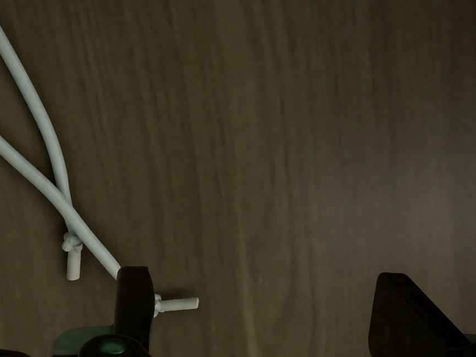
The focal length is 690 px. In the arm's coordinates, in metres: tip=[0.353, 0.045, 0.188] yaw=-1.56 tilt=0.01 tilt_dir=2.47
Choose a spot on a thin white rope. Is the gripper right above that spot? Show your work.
Thin white rope: pixel (10, 56)
Going straight down, the gripper lands at: (202, 150)
Error right in the picture: about -0.087 m
Error up in the picture: about 0.040 m
Picture right, in the arm's axes = (cos(yaw), sin(yaw)) = (cos(-1.56), sin(-1.56)) = (0.011, -1.000)
Picture up, in the arm's axes = (-sin(yaw), cos(yaw)) = (1.000, 0.011)
Move = error right * picture right + error up * picture up = -0.087 * (0.011, -1.000) + 0.040 * (1.000, 0.011) = (0.039, 0.087) m
Goal = tip + move = (0.353, 0.045) + (0.039, 0.087) = (0.392, 0.132) m
Length of the move = sqrt(0.039^2 + 0.087^2) = 0.095 m
Lined up (within 0.02 m)? 0.095 >= 0.02, so no
